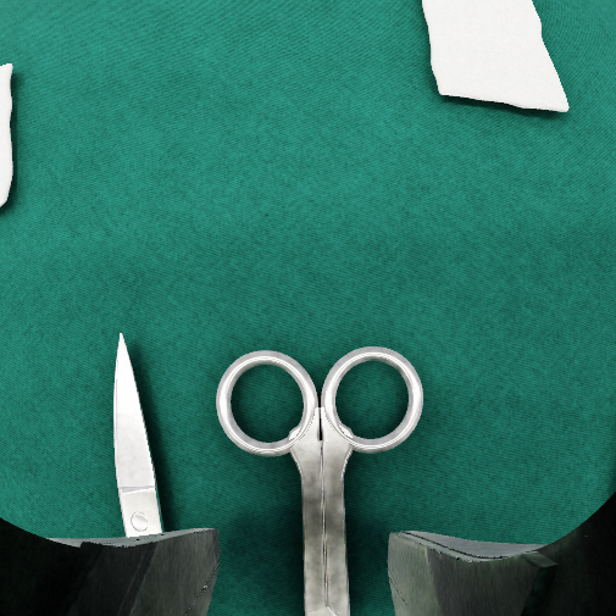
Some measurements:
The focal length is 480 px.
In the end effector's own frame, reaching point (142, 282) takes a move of 0.05 meters to the left, 0.05 meters up and 0.05 meters forward.
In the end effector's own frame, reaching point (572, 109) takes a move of 0.10 meters to the right, 0.10 meters up and 0.08 meters forward.
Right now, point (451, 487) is 0.05 meters from the gripper tips.
